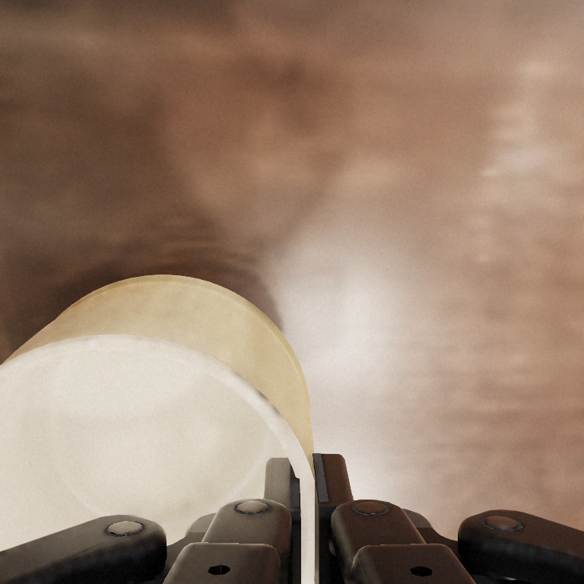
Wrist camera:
Q1. Which is closest to the camera between the surface at column 106, row 549 and the surface at column 160, row 426?
A1. the surface at column 106, row 549

Q2. Estimate depth: the surface at column 30, row 360.
A2. 11.9 centimetres

Q3. depth from camera for the surface at column 141, row 550
A3. 8.9 centimetres

Q4. Please report the distance between the lens and the surface at column 195, row 292.
A4. 17.8 centimetres

Q5. What depth would a depth sensor at the camera report for the surface at column 92, row 301?
A5. 16.7 centimetres

